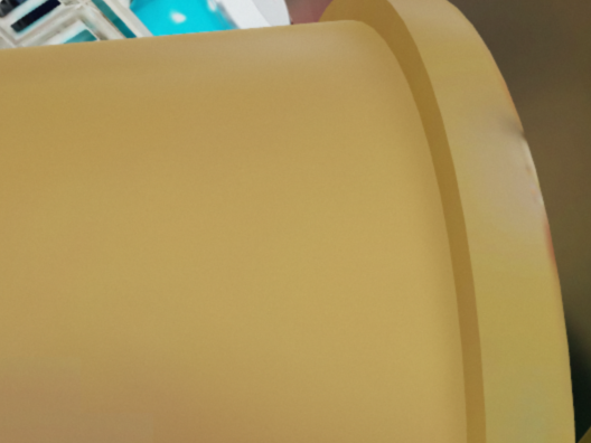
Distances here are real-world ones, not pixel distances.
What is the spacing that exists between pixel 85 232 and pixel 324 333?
2.5cm

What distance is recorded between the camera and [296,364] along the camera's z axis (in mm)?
86

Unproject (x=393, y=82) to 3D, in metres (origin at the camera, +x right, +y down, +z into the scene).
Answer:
(0.011, -0.015, 0.105)

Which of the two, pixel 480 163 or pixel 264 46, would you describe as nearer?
pixel 480 163

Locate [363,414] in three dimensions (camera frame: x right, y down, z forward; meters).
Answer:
(0.006, 0.018, 0.085)

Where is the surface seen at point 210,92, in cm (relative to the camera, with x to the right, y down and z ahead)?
(-1.0, -1.5, 10.3)

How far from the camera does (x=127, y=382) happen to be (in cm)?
8.4

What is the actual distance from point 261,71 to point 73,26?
0.446m

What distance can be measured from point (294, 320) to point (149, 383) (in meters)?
0.015

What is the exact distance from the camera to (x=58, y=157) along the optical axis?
94 mm

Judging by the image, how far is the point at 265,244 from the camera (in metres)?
0.090

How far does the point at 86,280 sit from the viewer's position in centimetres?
8.6

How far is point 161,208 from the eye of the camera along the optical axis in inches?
3.57

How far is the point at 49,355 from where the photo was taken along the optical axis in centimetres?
8.3

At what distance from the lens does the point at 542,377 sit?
0.083 metres

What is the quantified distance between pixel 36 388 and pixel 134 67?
1.68 inches

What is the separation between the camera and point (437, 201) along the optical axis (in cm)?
9.4

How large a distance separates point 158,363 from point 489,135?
0.039 metres

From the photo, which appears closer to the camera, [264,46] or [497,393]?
[497,393]

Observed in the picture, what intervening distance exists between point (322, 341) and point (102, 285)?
0.022 metres
